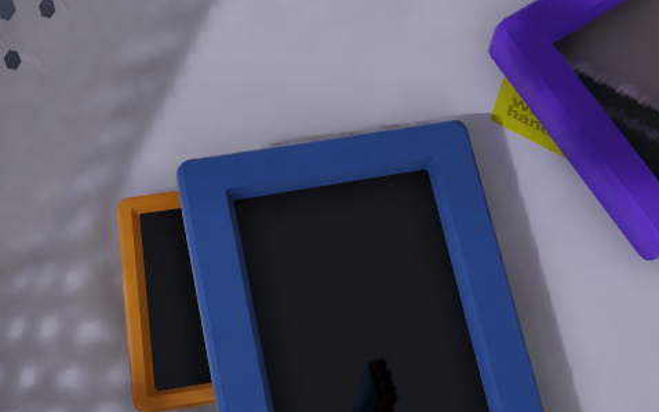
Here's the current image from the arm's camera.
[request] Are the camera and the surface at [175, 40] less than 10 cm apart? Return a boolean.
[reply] False
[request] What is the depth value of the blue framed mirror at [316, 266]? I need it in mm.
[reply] 200
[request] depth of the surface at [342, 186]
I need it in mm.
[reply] 207
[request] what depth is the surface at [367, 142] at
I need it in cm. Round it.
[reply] 21
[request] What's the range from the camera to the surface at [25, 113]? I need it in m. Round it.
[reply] 0.21
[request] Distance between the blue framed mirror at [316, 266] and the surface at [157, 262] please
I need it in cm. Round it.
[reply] 4
